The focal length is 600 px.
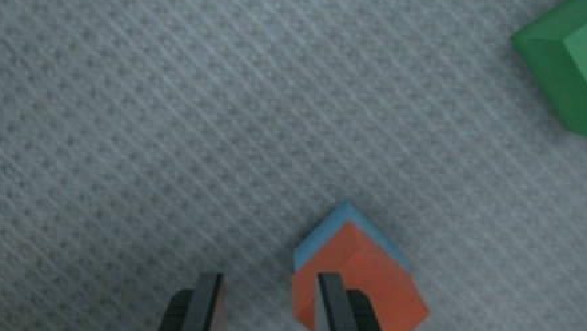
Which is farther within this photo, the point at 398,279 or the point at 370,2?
the point at 370,2

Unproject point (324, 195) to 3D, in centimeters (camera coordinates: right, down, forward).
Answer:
(1.4, 1.4, 28.2)

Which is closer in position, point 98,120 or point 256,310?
point 98,120

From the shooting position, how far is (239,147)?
276 millimetres

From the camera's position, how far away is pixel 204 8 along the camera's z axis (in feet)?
0.857

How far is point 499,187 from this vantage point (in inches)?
11.15

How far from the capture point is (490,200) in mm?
285

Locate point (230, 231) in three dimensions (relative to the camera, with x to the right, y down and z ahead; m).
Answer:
(-0.030, 0.031, 0.285)

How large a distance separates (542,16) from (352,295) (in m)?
0.164

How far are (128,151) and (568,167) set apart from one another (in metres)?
0.202

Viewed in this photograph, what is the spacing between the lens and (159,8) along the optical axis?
10.26 inches

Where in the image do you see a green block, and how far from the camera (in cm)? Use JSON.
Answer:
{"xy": [579, 60], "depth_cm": 21.9}

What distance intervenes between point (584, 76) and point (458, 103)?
6.2cm

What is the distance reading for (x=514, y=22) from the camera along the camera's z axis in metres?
0.266

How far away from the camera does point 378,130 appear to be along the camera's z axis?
27.6 cm

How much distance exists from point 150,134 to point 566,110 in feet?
0.596

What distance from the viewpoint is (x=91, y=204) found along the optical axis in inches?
11.06
